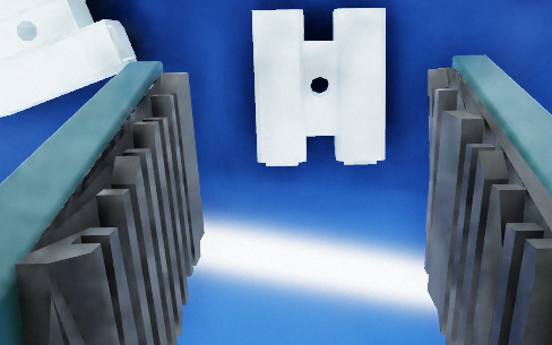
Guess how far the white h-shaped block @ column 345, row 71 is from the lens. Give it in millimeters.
85 mm or so.
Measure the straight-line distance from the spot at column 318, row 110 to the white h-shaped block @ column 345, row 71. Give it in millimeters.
My estimate is 6 mm.
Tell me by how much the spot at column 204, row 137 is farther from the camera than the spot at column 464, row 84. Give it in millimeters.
Roughly 25 mm farther from the camera.
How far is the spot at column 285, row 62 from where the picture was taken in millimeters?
It's about 85 mm away.
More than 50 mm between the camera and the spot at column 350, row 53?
Yes
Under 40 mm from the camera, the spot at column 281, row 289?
No
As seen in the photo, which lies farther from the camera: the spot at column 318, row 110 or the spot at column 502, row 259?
The spot at column 318, row 110, by depth.
